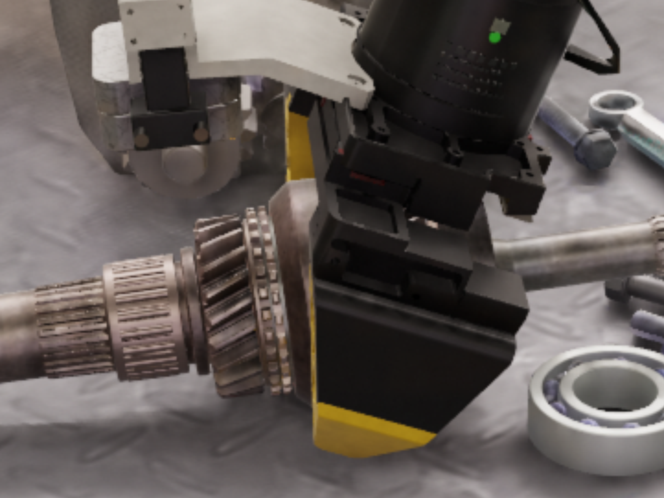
Question: Camera-wise, the spot at column 320, row 230 or the spot at column 578, row 311, which is closer? Tell me briefly.
Answer: That would be the spot at column 320, row 230.

Question: I'm wondering how far the dark grey bolt near column 600, row 155 is from the spot at column 561, row 74. (Unit: centimeters) Tell me briefly.
Answer: Best guess: 8.1 cm.

Question: Order the long gear shaft near column 228, row 289 and the dark grey bolt near column 600, row 155 by distance to the camera: which is closest? Tell me briefly.
Answer: Closer: the long gear shaft

Question: Please report the distance between the lens and the ball bearing near column 613, row 441. (Unit: centimeters) Tell me briefly.
Answer: About 82.3 cm.

Question: Camera-to-spot at column 506, row 33 range? (Unit: centimeters) Tell me briefly.
Answer: 78.9 cm from the camera.

Question: Checking: how far is the spot at column 254, row 122 from the long gear shaft near column 228, row 289? (Unit: centimeters) Tell me briefly.
Answer: roughly 12.4 cm

